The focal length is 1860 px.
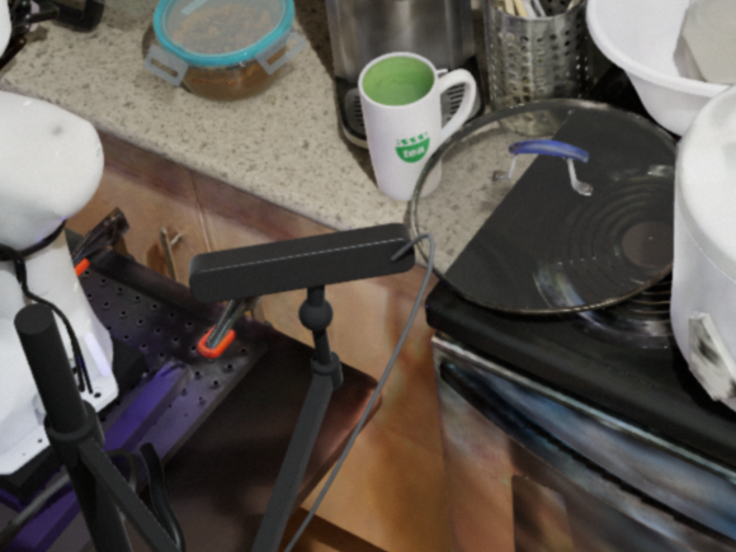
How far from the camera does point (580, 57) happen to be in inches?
79.33

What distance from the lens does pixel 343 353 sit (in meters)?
2.290

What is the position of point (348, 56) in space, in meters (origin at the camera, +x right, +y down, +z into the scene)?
(-0.022, -0.249, 2.107)

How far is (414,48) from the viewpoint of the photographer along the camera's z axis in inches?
83.09

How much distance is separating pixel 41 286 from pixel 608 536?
0.646 m

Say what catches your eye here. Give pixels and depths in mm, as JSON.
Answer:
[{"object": "plastic container lid", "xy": [212, 10], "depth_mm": 2145}, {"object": "large round glass lid", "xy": [557, 237], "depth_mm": 1861}]

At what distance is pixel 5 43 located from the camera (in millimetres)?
1656

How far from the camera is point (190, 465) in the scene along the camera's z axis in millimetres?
1969

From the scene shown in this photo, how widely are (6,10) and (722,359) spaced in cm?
71.0

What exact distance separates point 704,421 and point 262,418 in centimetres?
50.2

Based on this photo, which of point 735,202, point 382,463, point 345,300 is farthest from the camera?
point 382,463

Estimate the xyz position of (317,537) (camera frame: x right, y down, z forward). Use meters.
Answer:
(-0.075, 0.393, 2.791)

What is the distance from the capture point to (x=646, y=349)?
181.2 cm

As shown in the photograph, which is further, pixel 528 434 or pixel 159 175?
pixel 159 175

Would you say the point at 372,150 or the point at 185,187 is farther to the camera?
the point at 185,187

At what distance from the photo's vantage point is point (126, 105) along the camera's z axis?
218.0cm

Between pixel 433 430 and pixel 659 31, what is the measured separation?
0.579m

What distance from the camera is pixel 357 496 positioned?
100.19 inches
